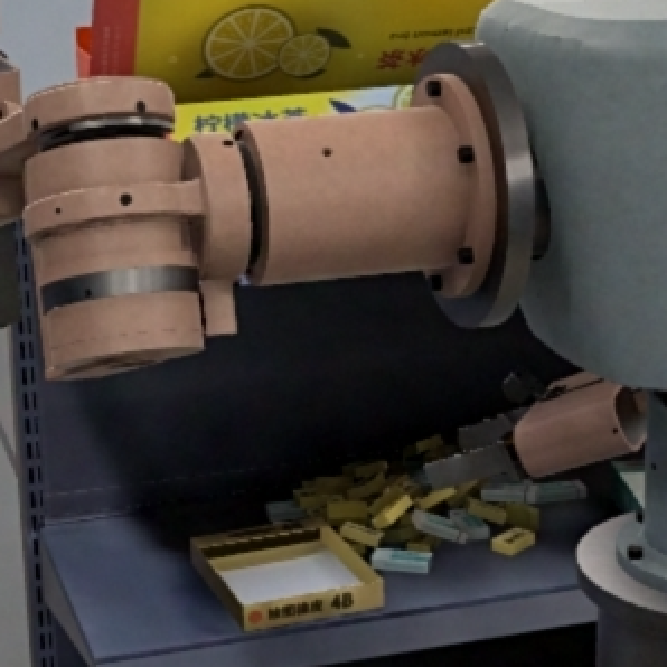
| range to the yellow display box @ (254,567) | 170.9 cm |
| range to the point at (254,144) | 103.7 cm |
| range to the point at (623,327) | 107.2 cm |
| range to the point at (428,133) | 105.7 cm |
